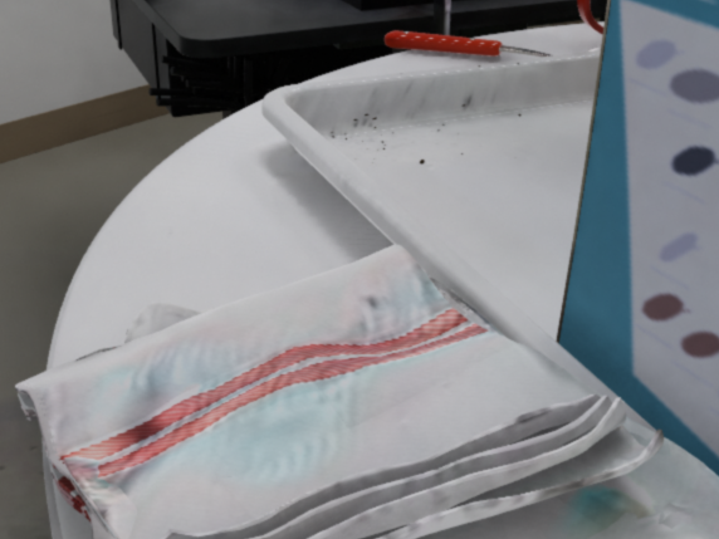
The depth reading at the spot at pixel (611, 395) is 12.4 inches.
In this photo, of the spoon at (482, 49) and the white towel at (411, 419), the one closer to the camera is the white towel.
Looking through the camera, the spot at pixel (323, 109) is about 22.9 inches away.
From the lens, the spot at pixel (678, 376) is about 12.0 inches away.
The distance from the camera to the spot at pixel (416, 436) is 10.9 inches.
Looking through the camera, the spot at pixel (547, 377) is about 11.2 inches away.
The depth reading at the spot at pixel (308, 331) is 12.8 inches.
